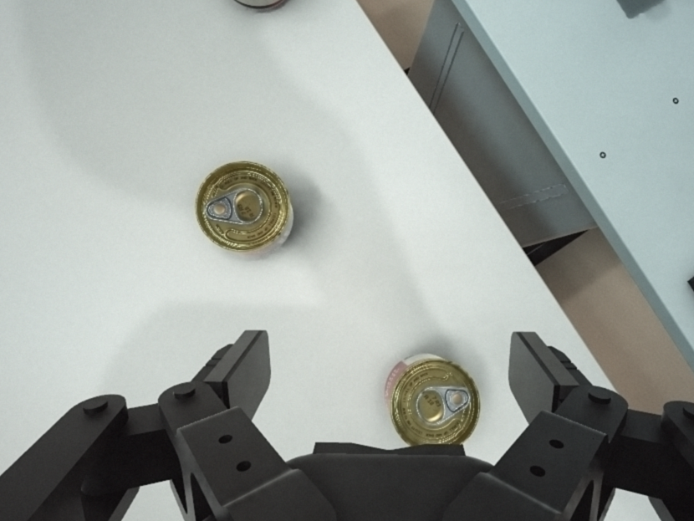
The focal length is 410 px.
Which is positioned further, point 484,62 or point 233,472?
point 484,62

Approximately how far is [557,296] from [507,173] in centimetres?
54.6

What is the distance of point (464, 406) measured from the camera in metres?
0.235

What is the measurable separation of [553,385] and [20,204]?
1.034ft

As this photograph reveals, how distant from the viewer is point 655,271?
0.294 m

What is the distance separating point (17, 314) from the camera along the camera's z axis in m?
0.266

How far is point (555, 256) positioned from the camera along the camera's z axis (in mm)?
1069

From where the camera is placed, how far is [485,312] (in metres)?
0.278

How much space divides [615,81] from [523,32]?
8.3 centimetres

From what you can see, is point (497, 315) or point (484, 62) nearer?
point (497, 315)

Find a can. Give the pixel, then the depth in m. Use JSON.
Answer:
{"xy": [253, 195], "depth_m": 0.245}

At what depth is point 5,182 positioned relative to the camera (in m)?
0.274

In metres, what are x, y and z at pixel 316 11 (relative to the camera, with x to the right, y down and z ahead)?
(-0.021, -0.178, 0.295)

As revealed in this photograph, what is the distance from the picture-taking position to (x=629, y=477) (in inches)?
3.57

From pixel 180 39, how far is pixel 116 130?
0.076 meters

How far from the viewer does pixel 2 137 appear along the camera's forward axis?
0.277 m

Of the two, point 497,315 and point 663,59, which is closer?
point 497,315

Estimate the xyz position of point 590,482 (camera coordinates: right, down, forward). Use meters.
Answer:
(0.046, 0.042, 0.075)
